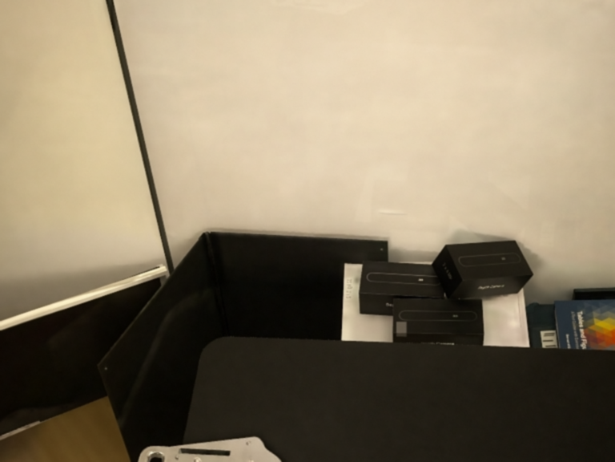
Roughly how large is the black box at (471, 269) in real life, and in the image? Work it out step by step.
True size ≈ 21.9 cm
Edge pixels: (435, 273), (528, 264)
Apparent size = sqrt((528 - 435)^2 + (273 - 264)^2) = 93 px
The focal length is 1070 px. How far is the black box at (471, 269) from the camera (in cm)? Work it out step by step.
Depth = focal length * true size / apparent size = 1070 * 21.9 / 93 = 252.0 cm
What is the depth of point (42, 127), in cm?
247.7
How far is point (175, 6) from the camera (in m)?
2.177
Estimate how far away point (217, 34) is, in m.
2.214
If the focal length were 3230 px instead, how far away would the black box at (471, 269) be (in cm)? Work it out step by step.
Depth = focal length * true size / apparent size = 3230 * 21.9 / 93 = 760.6 cm
